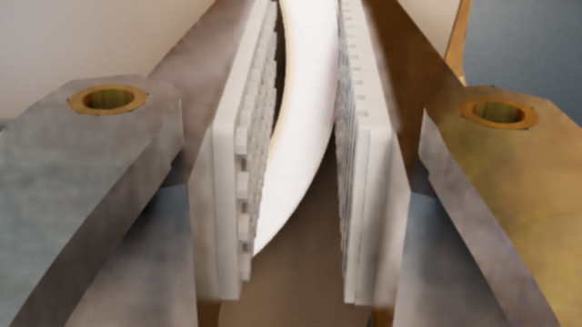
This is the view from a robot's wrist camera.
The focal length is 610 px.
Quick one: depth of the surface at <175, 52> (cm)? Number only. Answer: 7.1
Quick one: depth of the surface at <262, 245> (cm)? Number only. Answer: 10.8
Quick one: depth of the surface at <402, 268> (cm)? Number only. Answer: 4.9
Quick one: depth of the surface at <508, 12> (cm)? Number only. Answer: 60.7
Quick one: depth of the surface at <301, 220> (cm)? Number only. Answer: 12.8
